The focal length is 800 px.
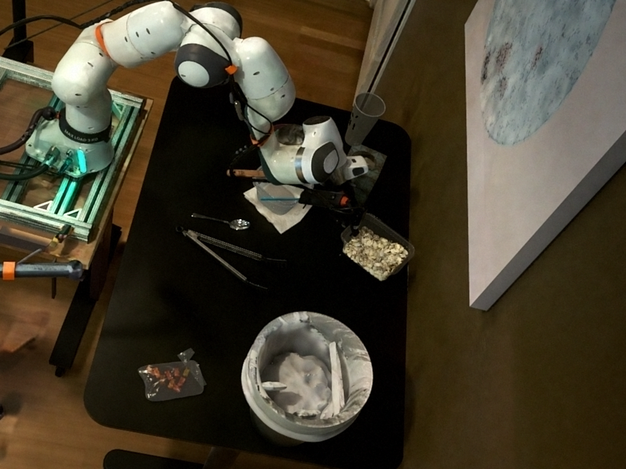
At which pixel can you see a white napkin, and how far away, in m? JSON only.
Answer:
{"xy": [299, 212], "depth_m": 2.341}

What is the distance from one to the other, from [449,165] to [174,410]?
96.9 cm

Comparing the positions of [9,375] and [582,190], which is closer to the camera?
[582,190]

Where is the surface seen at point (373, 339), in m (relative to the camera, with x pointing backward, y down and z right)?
(-2.172, 0.287, 0.165)

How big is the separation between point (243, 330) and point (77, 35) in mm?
1976

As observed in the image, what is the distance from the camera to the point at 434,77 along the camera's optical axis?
2536mm

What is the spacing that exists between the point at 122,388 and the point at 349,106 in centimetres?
210.0

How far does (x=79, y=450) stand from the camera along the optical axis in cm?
249.2

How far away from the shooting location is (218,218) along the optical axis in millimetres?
2263

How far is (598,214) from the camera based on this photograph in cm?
132.5

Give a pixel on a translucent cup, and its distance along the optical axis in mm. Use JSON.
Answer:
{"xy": [373, 112], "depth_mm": 2504}

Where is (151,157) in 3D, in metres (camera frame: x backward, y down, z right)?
(-2.323, -0.223, -0.470)

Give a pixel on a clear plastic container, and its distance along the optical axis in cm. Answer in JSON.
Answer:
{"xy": [350, 253], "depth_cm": 213.6}

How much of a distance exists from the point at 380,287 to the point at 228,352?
1.628 feet

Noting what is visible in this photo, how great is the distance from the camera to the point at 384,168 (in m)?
2.54

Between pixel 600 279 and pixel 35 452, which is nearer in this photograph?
pixel 600 279

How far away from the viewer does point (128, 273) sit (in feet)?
6.86

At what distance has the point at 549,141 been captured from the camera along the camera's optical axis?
147.4 centimetres

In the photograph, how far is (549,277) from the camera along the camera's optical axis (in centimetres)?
144.7

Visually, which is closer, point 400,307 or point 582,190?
point 582,190
